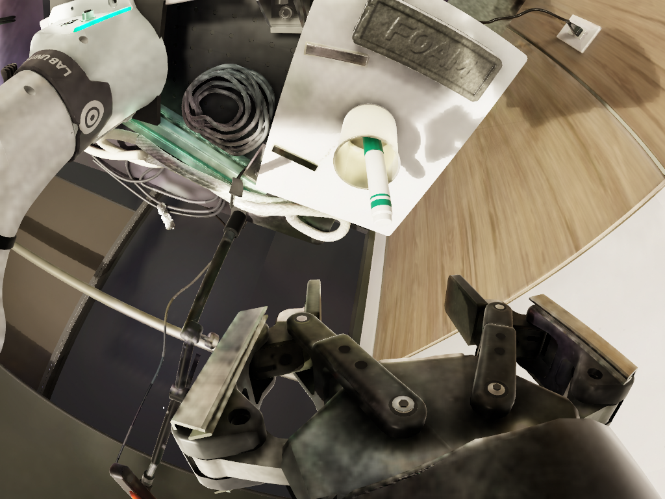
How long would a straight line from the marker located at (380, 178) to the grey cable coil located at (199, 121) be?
Best guess: 26.5 cm.
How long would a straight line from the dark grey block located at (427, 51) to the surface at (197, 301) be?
Best guess: 45.0 cm.
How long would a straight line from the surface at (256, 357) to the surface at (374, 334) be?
Best guess: 97.4 cm.
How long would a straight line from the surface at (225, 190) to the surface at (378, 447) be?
Best guess: 39.2 cm.
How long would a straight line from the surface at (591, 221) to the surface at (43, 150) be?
Best guess: 66.5 cm.
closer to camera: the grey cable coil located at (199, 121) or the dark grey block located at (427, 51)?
The dark grey block sits closer.
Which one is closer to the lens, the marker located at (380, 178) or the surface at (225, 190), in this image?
The marker located at (380, 178) sits closer.
